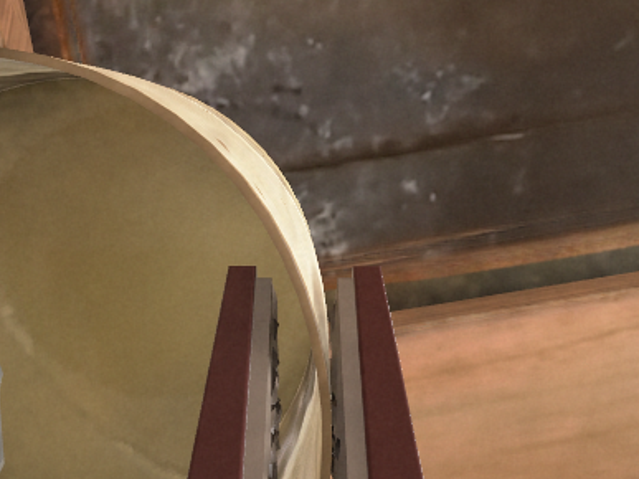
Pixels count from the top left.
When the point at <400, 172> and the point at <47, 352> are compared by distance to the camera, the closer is the point at <47, 352>.
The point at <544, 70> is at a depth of 12 inches.
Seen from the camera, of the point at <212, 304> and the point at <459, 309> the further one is the point at <459, 309>.
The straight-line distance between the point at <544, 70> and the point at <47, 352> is 9 inches.
